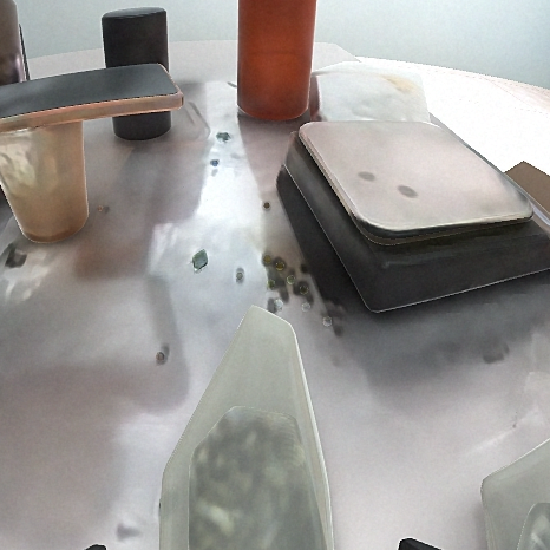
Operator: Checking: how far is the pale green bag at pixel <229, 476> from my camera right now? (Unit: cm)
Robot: ~13.4cm
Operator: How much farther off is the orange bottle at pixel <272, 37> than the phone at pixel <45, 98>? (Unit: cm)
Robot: ~15.8cm
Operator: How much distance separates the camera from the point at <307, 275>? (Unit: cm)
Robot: ~26.0cm
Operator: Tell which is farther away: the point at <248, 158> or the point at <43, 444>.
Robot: the point at <248, 158>
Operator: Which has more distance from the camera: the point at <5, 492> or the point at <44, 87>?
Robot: the point at <44, 87>
